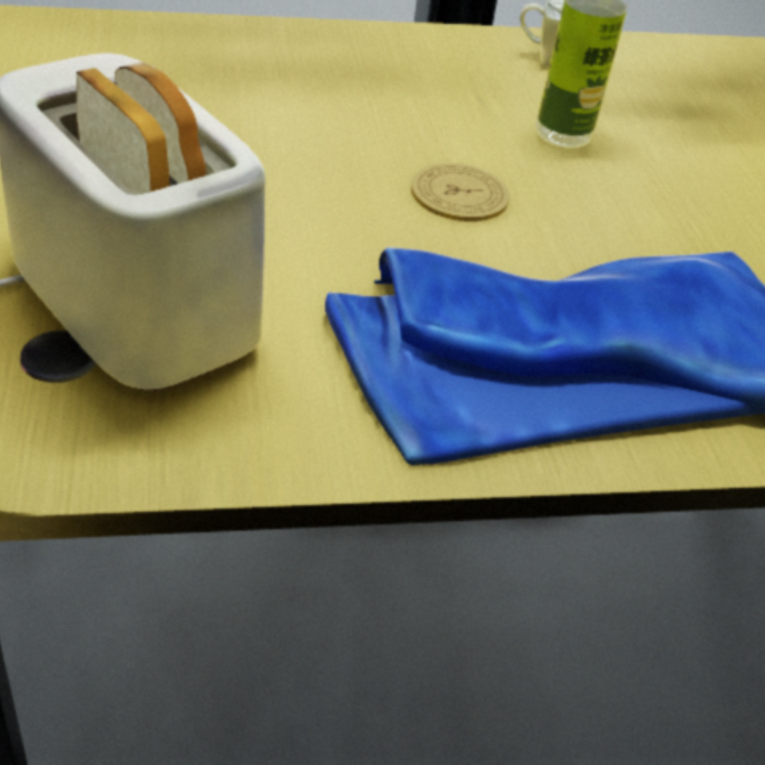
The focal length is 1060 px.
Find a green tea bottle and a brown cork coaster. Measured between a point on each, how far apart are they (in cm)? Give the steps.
Green tea bottle: at (571, 61), depth ≈ 108.2 cm
Brown cork coaster: at (469, 190), depth ≈ 104.9 cm
Difference in the image plane ≈ 17.5 cm
Depth difference = 108.2 - 104.9 = 3.3 cm
Total distance = √(difference in the image plane² + depth difference²) = √(17.5² + 3.3²) = 17.8 cm
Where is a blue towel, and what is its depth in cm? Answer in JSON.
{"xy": [518, 378], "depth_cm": 83.5}
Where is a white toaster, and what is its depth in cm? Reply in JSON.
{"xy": [69, 235], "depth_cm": 74.0}
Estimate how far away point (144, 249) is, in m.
0.699
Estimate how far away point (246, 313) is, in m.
0.792
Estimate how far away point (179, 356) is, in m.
0.772
